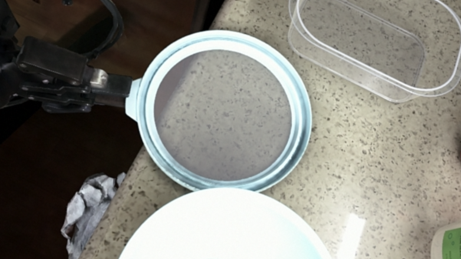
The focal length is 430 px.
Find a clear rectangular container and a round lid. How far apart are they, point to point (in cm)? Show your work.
Clear rectangular container: pixel (376, 67), depth: about 51.6 cm
Round lid: pixel (245, 118), depth: about 46.9 cm
Difference across the image: about 17.2 cm
Depth difference = 51.6 - 46.9 = 4.7 cm
Distance = sqrt(difference across the image^2 + depth difference^2) = sqrt(17.2^2 + 4.7^2) = 17.8 cm
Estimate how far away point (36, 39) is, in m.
0.386
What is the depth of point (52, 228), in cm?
120.7
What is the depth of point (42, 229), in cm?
120.3
